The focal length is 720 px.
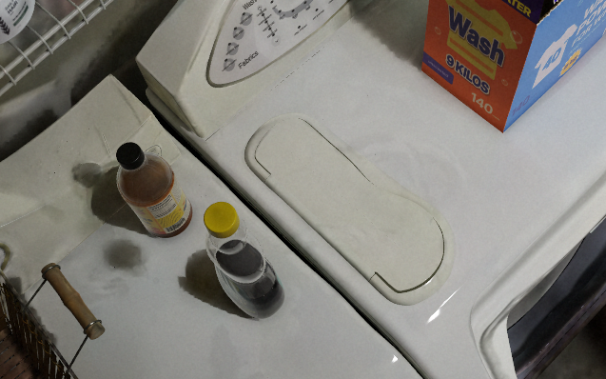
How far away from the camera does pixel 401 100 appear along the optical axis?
1.036 meters

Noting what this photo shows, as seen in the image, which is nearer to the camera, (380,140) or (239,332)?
(239,332)

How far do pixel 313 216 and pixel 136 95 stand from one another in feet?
2.199

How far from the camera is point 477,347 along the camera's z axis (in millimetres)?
918

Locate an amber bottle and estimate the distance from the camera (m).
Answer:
(159, 183), 0.864 m

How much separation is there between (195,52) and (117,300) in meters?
0.346

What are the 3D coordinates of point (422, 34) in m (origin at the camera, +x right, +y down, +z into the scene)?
(0.179, -0.231, 1.080)

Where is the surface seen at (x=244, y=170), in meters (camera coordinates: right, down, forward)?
(-0.083, -0.026, 1.011)

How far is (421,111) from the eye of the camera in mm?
1025

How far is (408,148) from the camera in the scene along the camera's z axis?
1.003 meters

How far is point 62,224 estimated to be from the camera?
3.152ft

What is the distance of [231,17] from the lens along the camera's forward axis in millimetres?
981

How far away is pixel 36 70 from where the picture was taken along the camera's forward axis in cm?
123.0

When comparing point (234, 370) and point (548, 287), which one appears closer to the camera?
point (234, 370)

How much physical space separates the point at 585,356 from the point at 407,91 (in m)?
1.045

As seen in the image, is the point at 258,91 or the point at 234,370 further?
the point at 258,91

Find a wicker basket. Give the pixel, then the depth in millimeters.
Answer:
(73, 301), 805 millimeters

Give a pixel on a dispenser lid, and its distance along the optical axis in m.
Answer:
(400, 251), 0.931 m

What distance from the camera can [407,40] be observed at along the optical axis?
1078 millimetres

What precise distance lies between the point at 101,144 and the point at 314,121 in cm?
29.6
